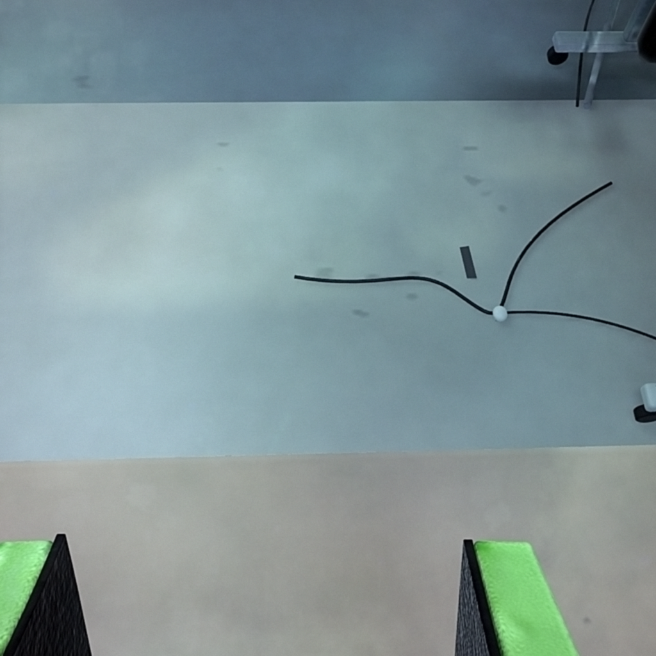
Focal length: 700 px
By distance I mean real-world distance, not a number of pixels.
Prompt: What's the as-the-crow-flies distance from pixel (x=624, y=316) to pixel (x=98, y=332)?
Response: 1.07 meters.

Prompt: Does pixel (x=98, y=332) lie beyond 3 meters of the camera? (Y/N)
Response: N.

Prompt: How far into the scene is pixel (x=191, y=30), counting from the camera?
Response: 1.78 meters.

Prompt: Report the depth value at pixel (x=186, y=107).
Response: 1.67 meters.

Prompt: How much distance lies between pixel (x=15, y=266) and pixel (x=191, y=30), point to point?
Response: 0.77 meters.

